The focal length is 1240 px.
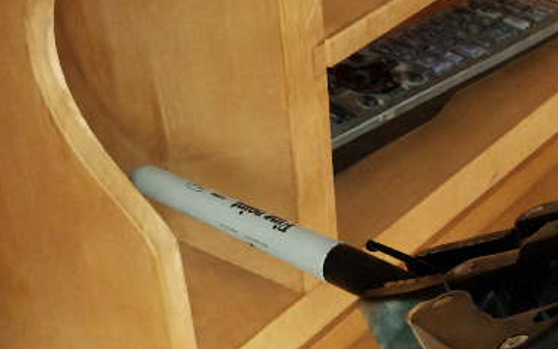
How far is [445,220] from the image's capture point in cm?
46.2

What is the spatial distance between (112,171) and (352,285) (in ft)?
0.236

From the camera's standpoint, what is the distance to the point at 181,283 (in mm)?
342

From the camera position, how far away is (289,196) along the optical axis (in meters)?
0.389

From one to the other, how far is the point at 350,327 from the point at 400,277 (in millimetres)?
299

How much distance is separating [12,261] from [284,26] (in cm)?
11.3

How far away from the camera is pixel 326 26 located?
0.383 meters

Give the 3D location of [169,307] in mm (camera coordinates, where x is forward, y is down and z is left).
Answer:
(341, 37, 30)

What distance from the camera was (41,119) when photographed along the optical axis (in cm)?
33.6

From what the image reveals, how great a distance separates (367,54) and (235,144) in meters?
0.121

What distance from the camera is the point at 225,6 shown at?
14.52 inches

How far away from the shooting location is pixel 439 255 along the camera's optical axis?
1.075 feet

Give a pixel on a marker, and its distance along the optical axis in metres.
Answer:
(304, 250), 0.349 metres

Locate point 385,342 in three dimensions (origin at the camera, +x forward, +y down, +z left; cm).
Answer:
(32.5, 4.4, -2.8)

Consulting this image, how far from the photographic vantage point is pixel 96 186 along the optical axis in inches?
13.15
